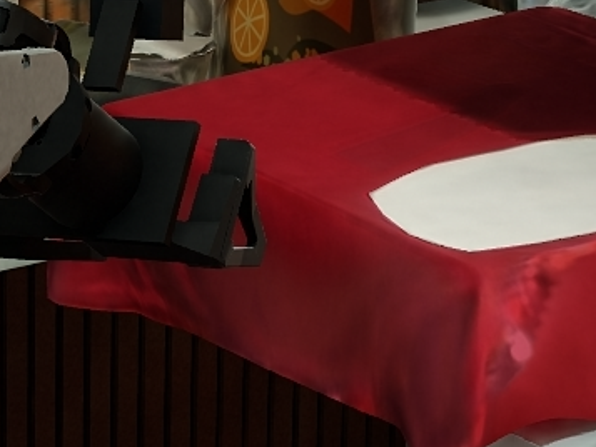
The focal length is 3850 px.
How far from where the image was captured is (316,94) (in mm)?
2483

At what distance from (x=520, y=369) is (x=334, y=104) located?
352mm

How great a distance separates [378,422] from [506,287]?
1.028 m

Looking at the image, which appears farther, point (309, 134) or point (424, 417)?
point (309, 134)

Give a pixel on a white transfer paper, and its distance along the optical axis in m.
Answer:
[588, 175], 2.323 m

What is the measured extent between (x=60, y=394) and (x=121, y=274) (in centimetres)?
51.4

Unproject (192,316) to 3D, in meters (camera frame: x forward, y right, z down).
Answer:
(2.411, -0.066, 0.058)

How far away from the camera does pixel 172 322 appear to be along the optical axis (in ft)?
7.988

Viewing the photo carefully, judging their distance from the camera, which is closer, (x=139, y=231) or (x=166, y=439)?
(x=139, y=231)

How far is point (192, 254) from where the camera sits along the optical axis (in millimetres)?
1892

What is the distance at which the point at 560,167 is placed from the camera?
7.673 feet

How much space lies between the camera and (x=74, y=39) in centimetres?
270.5

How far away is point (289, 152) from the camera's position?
7.778ft

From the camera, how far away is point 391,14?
2740 mm

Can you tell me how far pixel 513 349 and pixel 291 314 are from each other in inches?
8.10

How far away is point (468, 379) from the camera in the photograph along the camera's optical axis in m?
2.160

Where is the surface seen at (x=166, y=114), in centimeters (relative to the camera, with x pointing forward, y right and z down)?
(244.5, -8.4, -6.9)
